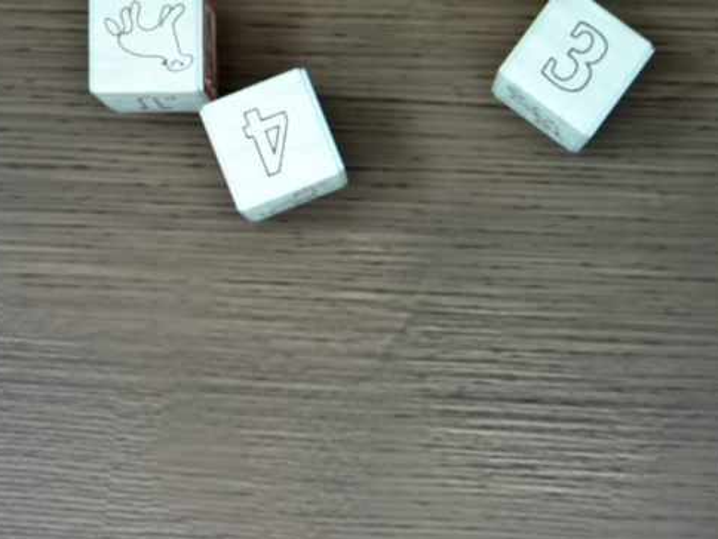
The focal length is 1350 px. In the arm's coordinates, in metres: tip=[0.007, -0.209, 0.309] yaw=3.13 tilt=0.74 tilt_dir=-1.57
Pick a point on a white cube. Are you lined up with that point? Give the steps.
White cube: pixel (290, 134)
Spot straight below the gripper: (371, 386)
Error right in the image ≈ -0.021 m
Error up in the image ≈ 0.066 m
Image right, in the arm's axes = (cos(yaw), sin(yaw)) = (cos(3.13), sin(3.13)) = (-1.000, 0.012)
Image up, in the arm's axes = (-sin(yaw), cos(yaw)) = (-0.012, -1.000)
Move = error right × image right + error up × image up = -0.021 × (-1.000, 0.012) + 0.066 × (-0.012, -1.000) = (0.020, -0.066) m
New position = tip + move = (0.007, -0.209) + (0.020, -0.066) = (0.027, -0.275) m
Distance to move = √(0.020² + (-0.066)²) = 0.069 m
Lined up (within 0.02 m)? 0.069 ≥ 0.02, so no
